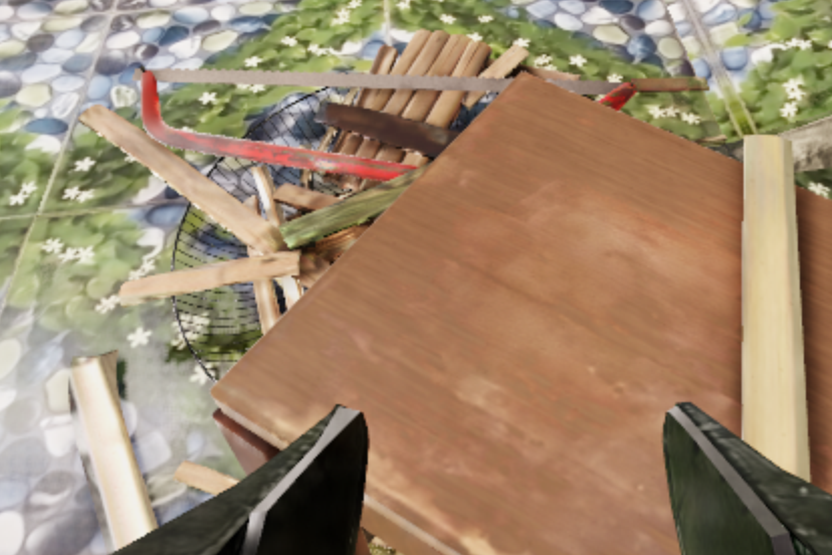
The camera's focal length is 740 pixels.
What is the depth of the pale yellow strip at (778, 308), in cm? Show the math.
Actual span ≈ 2.3 cm
Opposite edges: (743, 310), (801, 307)
Span in the image = √((801 − 743)² + (310 − 307)²) = 58 px
Distance = focal length × actual span / span in the image = 740 × 2.3 / 58 = 29.3 cm
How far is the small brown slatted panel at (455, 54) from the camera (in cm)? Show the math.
Actual span ≈ 17.9 cm
Opposite edges: (377, 52), (526, 56)
Span in the image = √((526 − 377)² + (56 − 52)²) = 149 px
Distance = focal length × actual span / span in the image = 740 × 17.9 / 149 = 88.9 cm
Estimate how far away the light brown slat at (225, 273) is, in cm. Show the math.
Actual span ≈ 16.9 cm
Opposite edges: (120, 294), (299, 260)
Span in the image = √((299 − 120)² + (294 − 260)²) = 182 px
Distance = focal length × actual span / span in the image = 740 × 16.9 / 182 = 68.7 cm
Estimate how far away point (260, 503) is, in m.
0.096
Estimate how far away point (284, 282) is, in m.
0.729
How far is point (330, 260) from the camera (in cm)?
75.5
